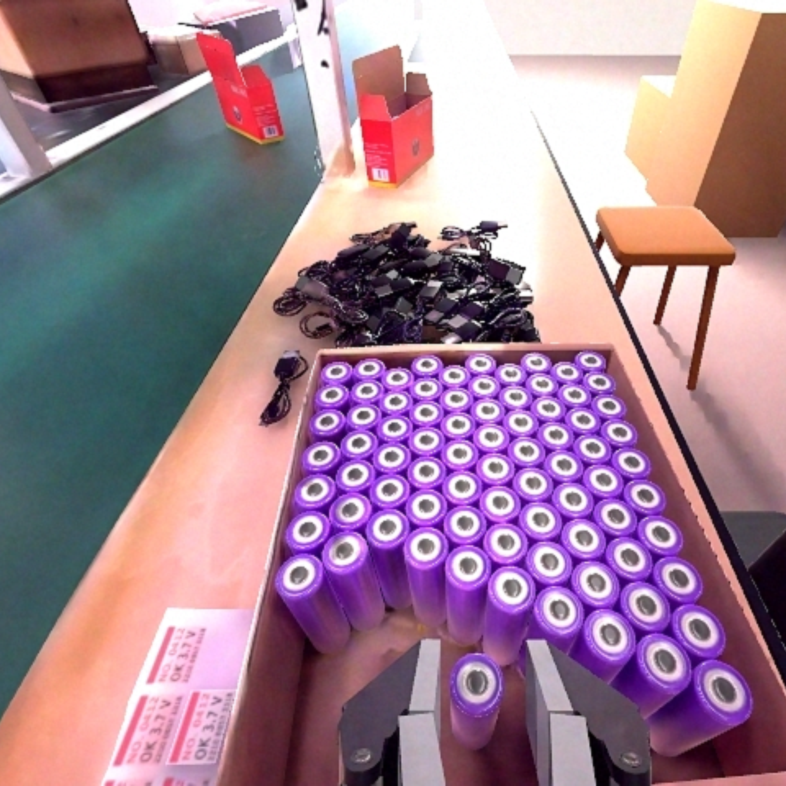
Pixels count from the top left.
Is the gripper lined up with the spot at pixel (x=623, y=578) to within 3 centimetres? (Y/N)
N
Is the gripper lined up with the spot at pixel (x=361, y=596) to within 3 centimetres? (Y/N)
N
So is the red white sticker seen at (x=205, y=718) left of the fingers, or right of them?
left
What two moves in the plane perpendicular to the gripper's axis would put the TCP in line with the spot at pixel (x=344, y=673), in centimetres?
6.0 centimetres left; 3.2 centimetres down
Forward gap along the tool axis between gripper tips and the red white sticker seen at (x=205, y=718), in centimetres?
5.6 centimetres
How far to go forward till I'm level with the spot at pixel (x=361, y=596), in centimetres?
5.1 centimetres
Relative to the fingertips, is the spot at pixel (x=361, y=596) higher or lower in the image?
higher
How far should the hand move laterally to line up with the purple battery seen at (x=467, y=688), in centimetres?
0.5 centimetres left
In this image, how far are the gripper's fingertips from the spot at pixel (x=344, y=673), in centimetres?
9.6 centimetres
